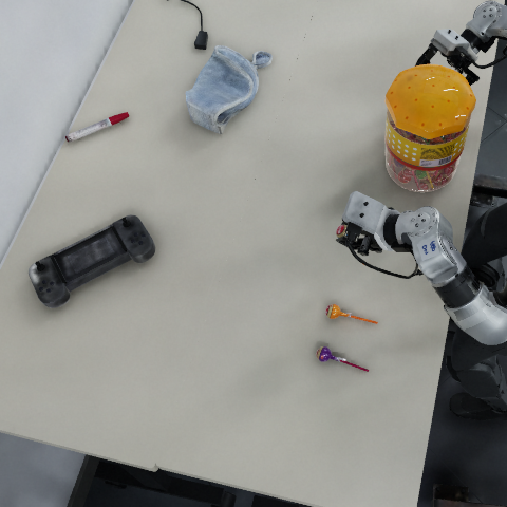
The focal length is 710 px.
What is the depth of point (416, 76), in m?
1.208
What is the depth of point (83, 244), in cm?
129.7
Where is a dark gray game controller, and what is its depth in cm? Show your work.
Pixel: (77, 256)
Endpoints: (35, 290), (148, 233)
Span in the image = √((148 - 35)² + (290 - 233)²) = 127 px
True span ≈ 21.6 cm
Depth = focal length × true span / span in the image = 710 × 21.6 / 127 = 120.8 cm
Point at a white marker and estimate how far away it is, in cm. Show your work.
Pixel: (92, 129)
Endpoints: (66, 139), (109, 121)
Span in the image = √((109 - 66)² + (139 - 121)²) = 47 px
True span ≈ 9.2 cm
Depth = focal length × true span / span in the image = 710 × 9.2 / 47 = 139.0 cm
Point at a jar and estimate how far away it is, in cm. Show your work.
Pixel: (406, 149)
Endpoints: (385, 147), (460, 155)
Span in the image = √((460 - 385)² + (155 - 147)²) = 75 px
True span ≈ 13.4 cm
Depth = focal length × true span / span in the image = 710 × 13.4 / 75 = 126.9 cm
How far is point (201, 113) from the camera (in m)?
1.403
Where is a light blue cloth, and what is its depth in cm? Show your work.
Pixel: (231, 87)
Endpoints: (202, 68), (252, 101)
Span in the image = √((252 - 202)² + (101 - 68)²) = 60 px
True span ≈ 12.7 cm
Depth = focal length × true span / span in the image = 710 × 12.7 / 60 = 150.3 cm
